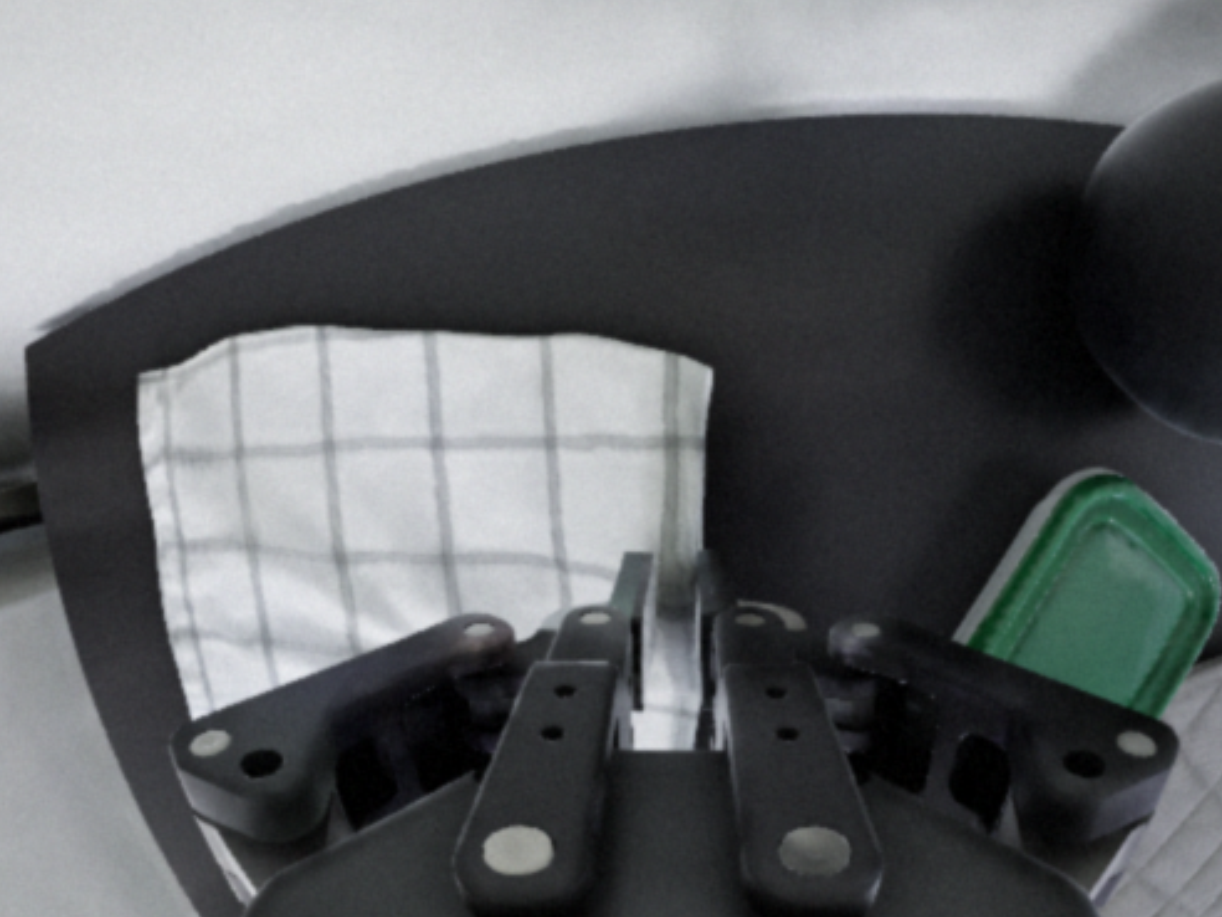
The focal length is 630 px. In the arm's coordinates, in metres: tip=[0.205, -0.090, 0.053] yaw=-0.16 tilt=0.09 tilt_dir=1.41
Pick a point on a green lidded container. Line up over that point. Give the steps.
Green lidded container: at (982, 610)
Going straight down, the gripper lands at: (677, 552)
Gap right in the picture ≈ 0.085 m
Gap up in the picture ≈ -0.012 m
Picture right, in the arm's axes = (cos(yaw), sin(yaw)) = (cos(-0.16), sin(-0.16)) = (0.987, -0.159)
Picture up, in the arm's axes = (-sin(yaw), cos(yaw)) = (0.159, 0.987)
Move = gap right * picture right + gap up * picture up = 0.085 * (0.987, -0.159) + (-0.012) * (0.159, 0.987) = (0.082, -0.025) m
Goal = tip + move = (0.205, -0.090) + (0.082, -0.025) = (0.287, -0.115) m
Length of the move = sqrt(0.082^2 + (-0.025)^2) = 0.086 m
Lined up already (within 0.02 m)? 0.086 >= 0.02, so no
